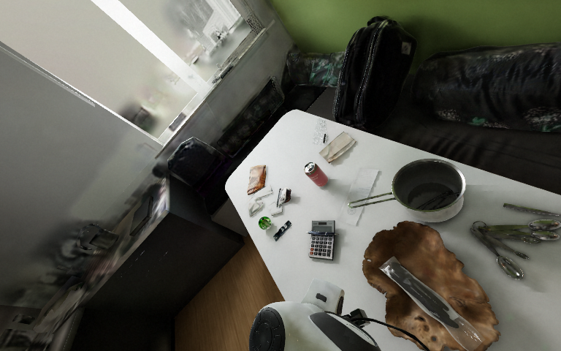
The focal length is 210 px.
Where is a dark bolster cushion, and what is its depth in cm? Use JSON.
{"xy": [509, 103], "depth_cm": 78.0}
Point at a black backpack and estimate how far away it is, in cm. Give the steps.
Position in the image: (364, 74)
Endpoints: (342, 63), (403, 84)
Apparent size = sqrt((403 - 342)**2 + (84 - 63)**2) = 65 px
Physical size ~ 34.1 cm
Depth = focal length * physical size / apparent size = 210 * 34.1 / 65 = 110.2 cm
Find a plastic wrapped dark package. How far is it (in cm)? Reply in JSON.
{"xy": [436, 304], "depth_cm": 47.7}
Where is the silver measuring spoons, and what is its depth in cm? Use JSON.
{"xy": [483, 237], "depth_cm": 52.6}
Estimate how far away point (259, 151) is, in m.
1.49
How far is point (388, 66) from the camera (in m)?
1.01
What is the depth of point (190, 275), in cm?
195.0
